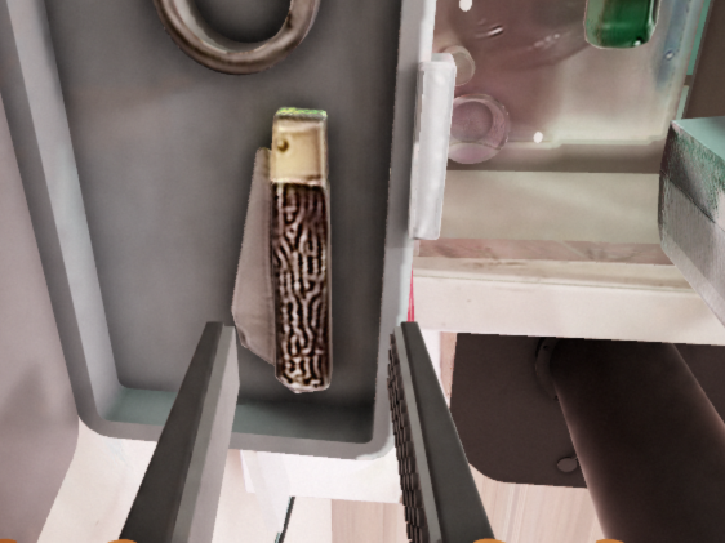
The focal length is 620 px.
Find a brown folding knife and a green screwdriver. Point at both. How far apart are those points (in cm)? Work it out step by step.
Brown folding knife: at (276, 332), depth ≈ 21.1 cm
Green screwdriver: at (625, 14), depth ≈ 21.1 cm
Gap in the image plane ≈ 16.0 cm
Depth gap = 21.1 − 21.1 = 0.0 cm
Distance = √(gap in the image plane² + depth gap²) = √(16.0² + 0.0²) = 16.0 cm
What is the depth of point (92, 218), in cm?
21.0
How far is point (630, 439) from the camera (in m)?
0.628
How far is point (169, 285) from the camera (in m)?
0.220
